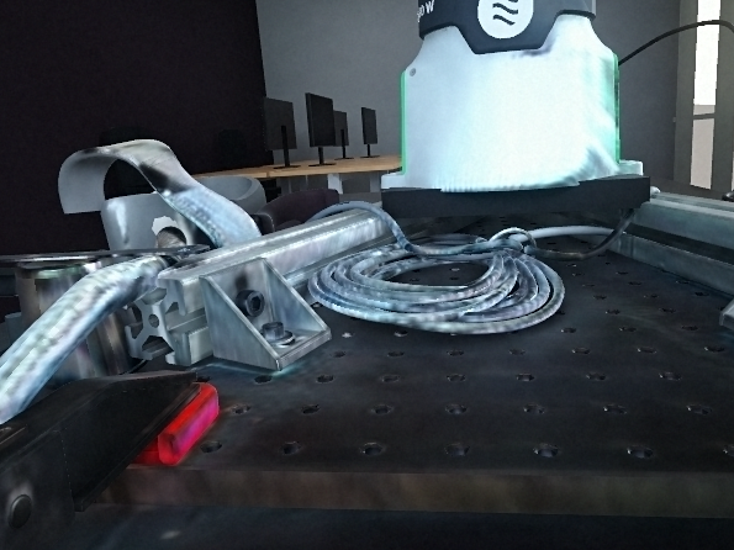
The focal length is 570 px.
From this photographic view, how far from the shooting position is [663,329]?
0.821 feet

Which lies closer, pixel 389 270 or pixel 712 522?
pixel 712 522

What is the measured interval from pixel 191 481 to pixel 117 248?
23.4cm

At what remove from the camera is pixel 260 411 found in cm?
20.2

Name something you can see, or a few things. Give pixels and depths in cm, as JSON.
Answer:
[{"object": "grey cable coil", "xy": [405, 299], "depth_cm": 26.6}]

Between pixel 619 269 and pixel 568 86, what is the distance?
11.9 cm

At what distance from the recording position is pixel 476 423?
0.598 ft

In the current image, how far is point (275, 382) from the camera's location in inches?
8.86

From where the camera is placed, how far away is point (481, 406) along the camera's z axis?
0.193 metres

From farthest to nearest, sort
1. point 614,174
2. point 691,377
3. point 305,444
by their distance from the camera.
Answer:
point 614,174 → point 691,377 → point 305,444

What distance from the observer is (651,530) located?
14.6 centimetres

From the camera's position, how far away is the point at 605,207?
1.187 ft

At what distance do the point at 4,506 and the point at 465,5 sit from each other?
344 mm

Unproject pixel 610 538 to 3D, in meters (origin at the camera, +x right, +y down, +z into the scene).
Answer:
(0.061, 0.066, 0.145)

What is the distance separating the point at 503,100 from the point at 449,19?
0.063 meters

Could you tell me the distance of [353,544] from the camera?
15.0 cm

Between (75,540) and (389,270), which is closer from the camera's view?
(75,540)

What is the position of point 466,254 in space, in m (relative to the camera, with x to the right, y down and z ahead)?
(0.060, -0.012, 0.341)
